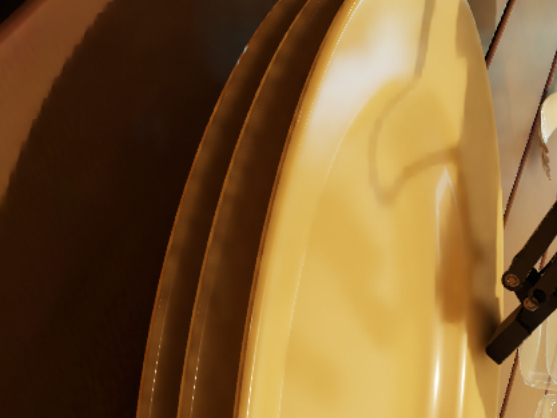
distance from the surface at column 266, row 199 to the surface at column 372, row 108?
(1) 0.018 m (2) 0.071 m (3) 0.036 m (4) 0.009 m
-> (2)
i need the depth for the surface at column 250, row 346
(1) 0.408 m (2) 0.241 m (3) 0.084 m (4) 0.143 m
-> (4)
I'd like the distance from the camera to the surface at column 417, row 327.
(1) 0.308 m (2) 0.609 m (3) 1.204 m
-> (1)
